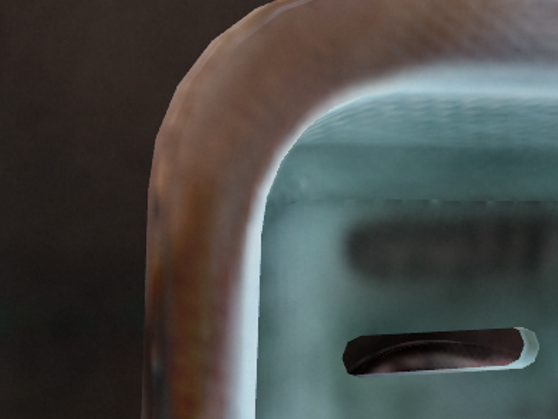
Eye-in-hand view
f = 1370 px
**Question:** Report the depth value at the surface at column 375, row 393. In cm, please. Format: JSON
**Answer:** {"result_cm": 12.2}

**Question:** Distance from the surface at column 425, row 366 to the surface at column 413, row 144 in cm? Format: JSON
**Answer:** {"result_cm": 23.5}

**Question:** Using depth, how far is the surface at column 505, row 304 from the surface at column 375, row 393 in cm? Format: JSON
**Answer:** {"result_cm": 1.5}

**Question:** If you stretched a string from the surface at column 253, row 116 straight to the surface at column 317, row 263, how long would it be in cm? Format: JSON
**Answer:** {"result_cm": 2.9}

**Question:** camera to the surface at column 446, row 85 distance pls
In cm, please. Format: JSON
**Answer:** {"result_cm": 10.0}

